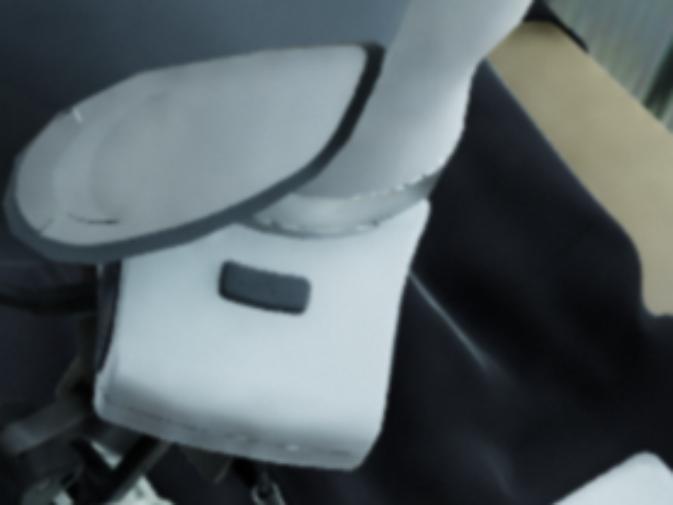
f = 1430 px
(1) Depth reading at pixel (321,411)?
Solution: about 31.7 centimeters
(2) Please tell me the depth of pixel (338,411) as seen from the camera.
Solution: about 31.8 centimeters
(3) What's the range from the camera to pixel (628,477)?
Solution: about 57.7 centimeters
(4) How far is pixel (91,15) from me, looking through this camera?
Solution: about 21.5 centimeters
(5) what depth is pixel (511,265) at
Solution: about 61.0 centimeters
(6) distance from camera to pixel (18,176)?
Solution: about 23.1 centimeters
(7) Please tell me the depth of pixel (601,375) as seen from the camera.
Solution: about 60.1 centimeters
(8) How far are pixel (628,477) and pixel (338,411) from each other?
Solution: about 28.8 centimeters
